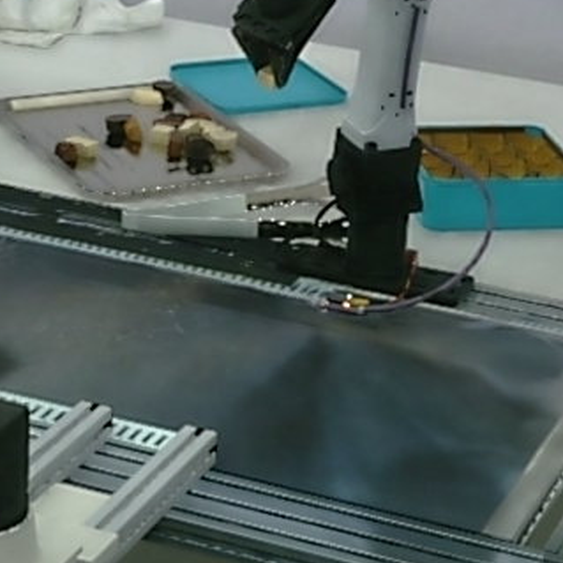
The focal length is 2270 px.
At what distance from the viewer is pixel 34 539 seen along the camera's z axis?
1.689 metres

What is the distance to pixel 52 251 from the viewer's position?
2.371 metres

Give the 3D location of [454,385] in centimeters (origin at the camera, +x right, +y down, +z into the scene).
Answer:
(16.2, 9.7, 212.1)

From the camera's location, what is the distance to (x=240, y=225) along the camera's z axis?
2.417 m

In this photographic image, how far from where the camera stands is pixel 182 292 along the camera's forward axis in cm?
229.1

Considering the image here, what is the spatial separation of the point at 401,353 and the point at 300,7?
511 mm

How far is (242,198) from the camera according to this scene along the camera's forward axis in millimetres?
2485

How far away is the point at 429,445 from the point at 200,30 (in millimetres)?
1268

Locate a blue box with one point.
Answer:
(553, 205)

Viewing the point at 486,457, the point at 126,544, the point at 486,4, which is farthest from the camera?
the point at 486,4

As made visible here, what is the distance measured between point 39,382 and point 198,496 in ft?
0.798

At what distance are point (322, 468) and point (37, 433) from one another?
0.827ft

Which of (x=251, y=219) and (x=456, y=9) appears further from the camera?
(x=456, y=9)

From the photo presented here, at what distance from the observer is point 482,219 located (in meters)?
2.491

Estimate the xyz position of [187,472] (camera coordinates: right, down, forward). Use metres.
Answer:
(-0.079, 0.160, 1.915)

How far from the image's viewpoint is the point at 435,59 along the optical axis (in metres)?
3.110

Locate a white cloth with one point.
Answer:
(0, 4)

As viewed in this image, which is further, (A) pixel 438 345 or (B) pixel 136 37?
(B) pixel 136 37

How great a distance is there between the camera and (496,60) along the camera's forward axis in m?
3.076
